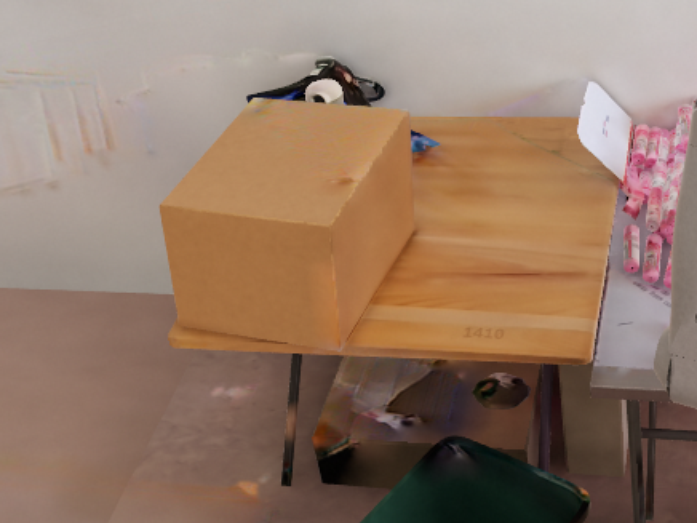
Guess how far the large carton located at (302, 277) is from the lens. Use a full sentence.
The large carton located at (302, 277) appears at a camera distance of 2.2 meters.
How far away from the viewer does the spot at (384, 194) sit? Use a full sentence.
From the lens, the spot at (384, 194) is about 2.3 meters away.
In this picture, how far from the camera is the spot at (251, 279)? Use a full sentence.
The picture puts the spot at (251, 279) at a depth of 2.2 meters.
